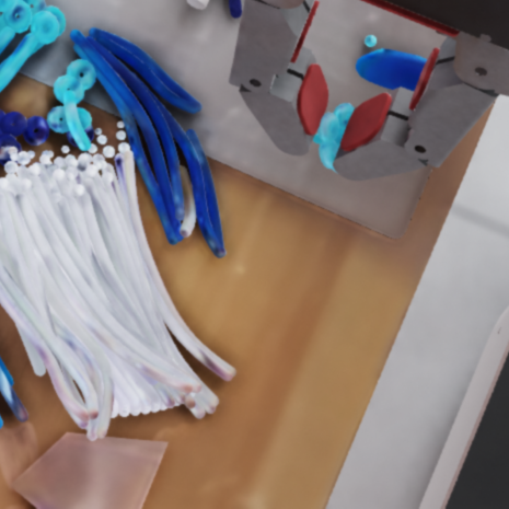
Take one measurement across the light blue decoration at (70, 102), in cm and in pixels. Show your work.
Actual size ≈ 4.4 cm
Edge pixels: (70, 142), (72, 61)
Size in pixels = √((72 - 70)² + (142 - 61)²) = 81 px
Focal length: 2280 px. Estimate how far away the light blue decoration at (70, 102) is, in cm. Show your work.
Depth = focal length · actual size / size in pixels = 2280 · 4.4 / 81 = 123.9 cm
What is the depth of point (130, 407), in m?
1.168
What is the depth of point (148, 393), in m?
1.164
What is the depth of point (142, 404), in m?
1.163
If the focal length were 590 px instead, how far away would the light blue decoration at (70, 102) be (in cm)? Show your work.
Depth = focal length · actual size / size in pixels = 590 · 4.4 / 81 = 32.0 cm
